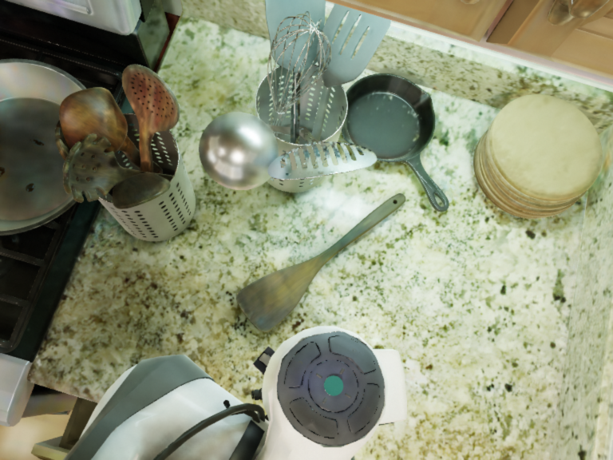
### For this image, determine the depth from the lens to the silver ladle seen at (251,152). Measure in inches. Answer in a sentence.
By my estimate, the silver ladle seen at (251,152) is 22.6 inches from the camera.

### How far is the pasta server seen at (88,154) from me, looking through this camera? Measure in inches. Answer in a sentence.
From where the picture was taken, the pasta server seen at (88,154) is about 23.4 inches away.

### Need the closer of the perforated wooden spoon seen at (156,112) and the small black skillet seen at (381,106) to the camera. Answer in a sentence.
Looking at the perforated wooden spoon seen at (156,112) and the small black skillet seen at (381,106), what sits nearer the lens is the perforated wooden spoon.

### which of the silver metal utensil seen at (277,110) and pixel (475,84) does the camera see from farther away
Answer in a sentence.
Checking the silver metal utensil seen at (277,110) against pixel (475,84), the farther from the camera turns out to be pixel (475,84).

